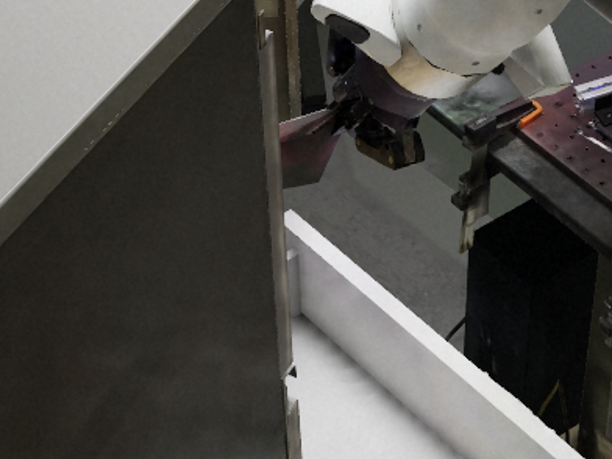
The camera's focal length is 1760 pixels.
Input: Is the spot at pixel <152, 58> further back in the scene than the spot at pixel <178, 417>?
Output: No
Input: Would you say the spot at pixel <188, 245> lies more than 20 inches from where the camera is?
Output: Yes
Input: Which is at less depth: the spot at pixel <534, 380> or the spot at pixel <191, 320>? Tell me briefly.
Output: The spot at pixel <191, 320>, it seems.
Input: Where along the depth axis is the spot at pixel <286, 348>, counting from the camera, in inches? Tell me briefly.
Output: About 43.6 inches from the camera.
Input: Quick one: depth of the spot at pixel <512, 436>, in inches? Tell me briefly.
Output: Roughly 62.3 inches.
